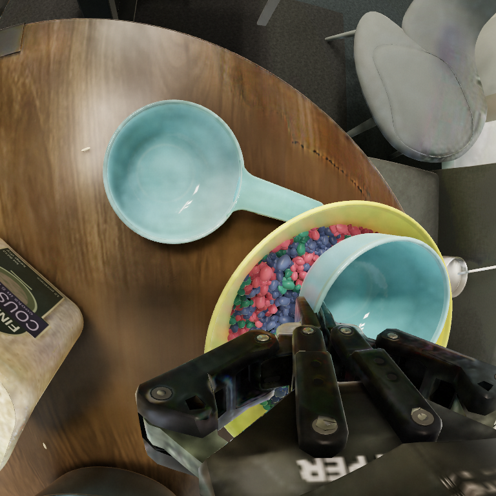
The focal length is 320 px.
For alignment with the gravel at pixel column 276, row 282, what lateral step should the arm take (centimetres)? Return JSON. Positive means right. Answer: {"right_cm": -1.5}
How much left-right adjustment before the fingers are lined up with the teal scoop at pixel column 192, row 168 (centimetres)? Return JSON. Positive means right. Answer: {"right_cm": -6.9}
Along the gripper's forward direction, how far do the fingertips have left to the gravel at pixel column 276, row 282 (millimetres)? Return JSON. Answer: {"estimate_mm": 31}
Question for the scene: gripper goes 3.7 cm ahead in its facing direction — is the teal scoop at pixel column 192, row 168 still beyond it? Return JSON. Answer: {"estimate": true}
